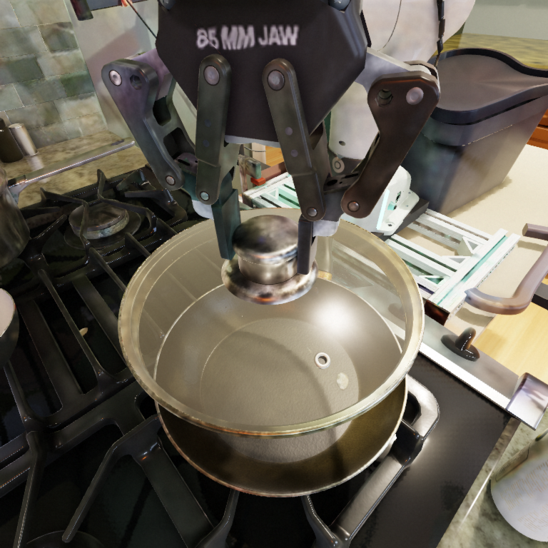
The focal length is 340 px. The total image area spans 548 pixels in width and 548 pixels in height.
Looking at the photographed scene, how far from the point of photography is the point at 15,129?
30.84 inches

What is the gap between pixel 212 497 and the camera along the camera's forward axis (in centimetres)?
28.7

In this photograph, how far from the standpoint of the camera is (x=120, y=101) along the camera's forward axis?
152 millimetres

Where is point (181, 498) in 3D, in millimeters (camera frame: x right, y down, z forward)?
(-72, 176, 265)

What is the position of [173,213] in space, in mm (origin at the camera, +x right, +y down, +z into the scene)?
(-172, -103, 578)

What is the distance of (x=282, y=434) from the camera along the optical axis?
153 millimetres

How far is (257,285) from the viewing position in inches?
7.71

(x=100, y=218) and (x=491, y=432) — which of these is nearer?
(x=491, y=432)

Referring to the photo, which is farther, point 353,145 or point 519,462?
point 353,145

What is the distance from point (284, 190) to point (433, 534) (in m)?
0.670

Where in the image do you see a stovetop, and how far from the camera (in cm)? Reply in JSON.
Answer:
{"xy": [193, 518], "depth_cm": 25.5}

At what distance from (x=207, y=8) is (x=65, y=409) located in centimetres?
34.6

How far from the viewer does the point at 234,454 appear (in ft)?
0.837

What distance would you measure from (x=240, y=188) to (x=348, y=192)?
1.314 metres

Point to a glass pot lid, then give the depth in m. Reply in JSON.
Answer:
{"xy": [262, 333], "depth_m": 0.180}

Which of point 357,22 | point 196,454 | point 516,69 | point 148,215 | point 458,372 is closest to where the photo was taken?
point 357,22

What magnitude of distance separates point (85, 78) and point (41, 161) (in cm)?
24.6

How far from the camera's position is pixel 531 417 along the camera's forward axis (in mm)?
326

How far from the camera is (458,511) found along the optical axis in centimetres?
27.6
